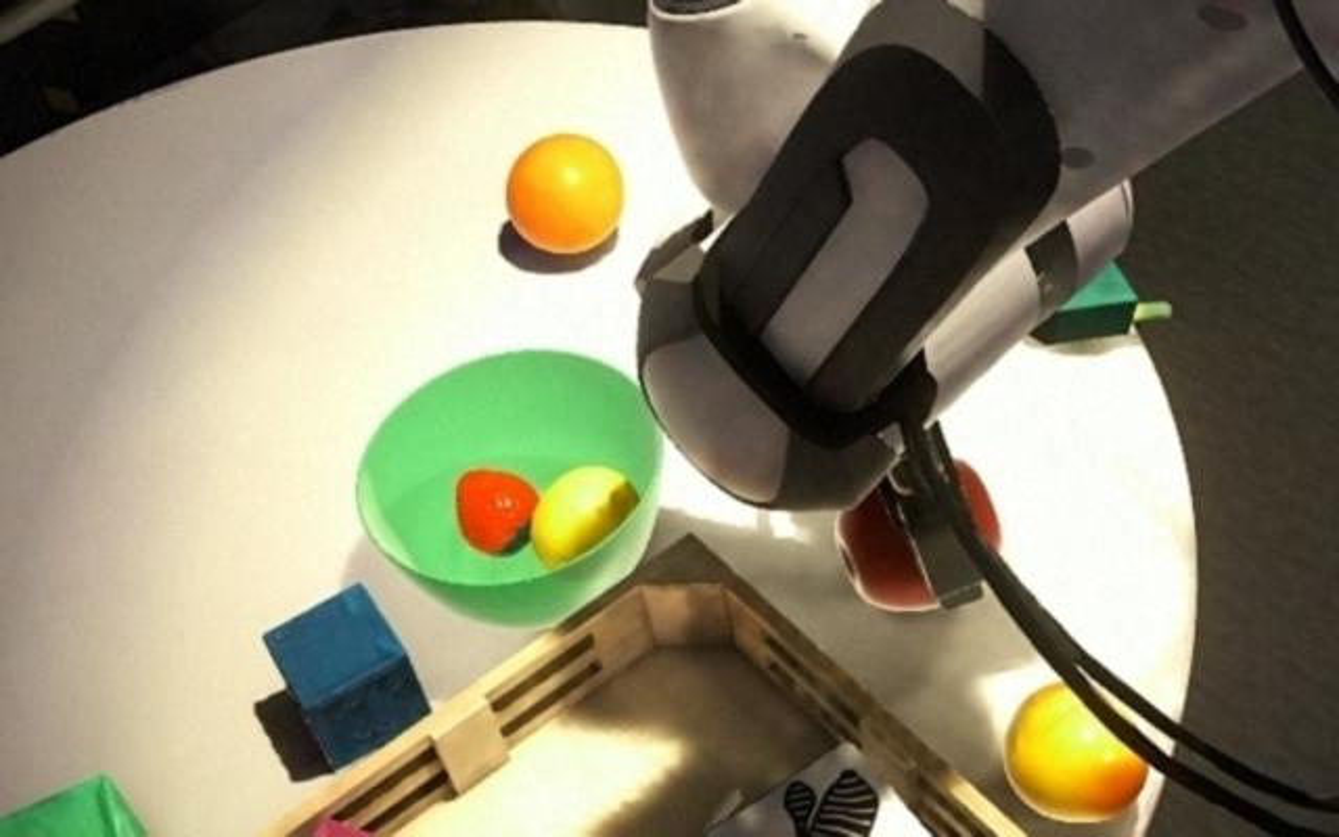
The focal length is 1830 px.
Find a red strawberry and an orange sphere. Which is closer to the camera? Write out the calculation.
Red strawberry: pixel (503, 524), depth ≈ 92.4 cm
Orange sphere: pixel (582, 204), depth ≈ 106.2 cm
Compare the depths: 92.4 < 106.2
Closer: red strawberry
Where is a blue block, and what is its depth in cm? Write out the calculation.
Pixel: (337, 679)
Edge pixels: (297, 704), (402, 644)
Size in the image = sqrt((402 - 297)^2 + (704 - 644)^2) = 121 px
Actual size ≈ 5.5 cm
Distance = focal length * actual size / size in the image = 1830 * 5.5 / 121 = 83.2 cm
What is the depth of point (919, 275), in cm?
45.7
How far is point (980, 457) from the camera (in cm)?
95.6
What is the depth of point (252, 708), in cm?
91.5
